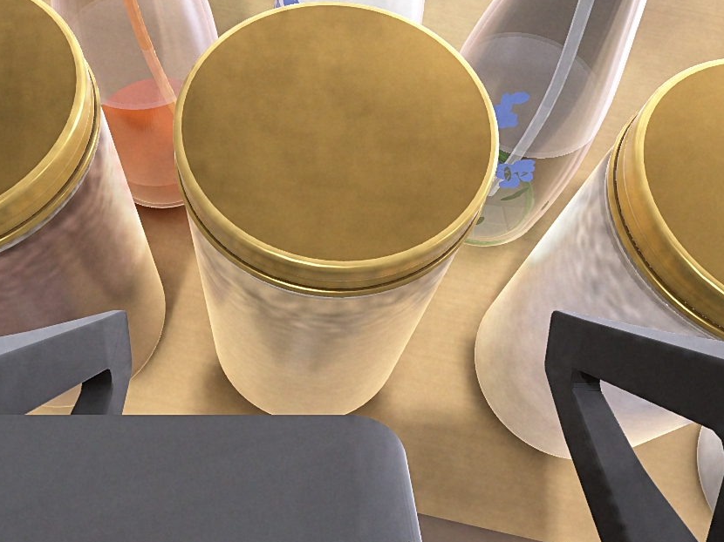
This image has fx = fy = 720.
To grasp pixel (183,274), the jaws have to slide left.
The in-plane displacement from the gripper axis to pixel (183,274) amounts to 7.0 cm to the left and 7.3 cm down.
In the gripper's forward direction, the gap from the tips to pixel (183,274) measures 19.1 cm.
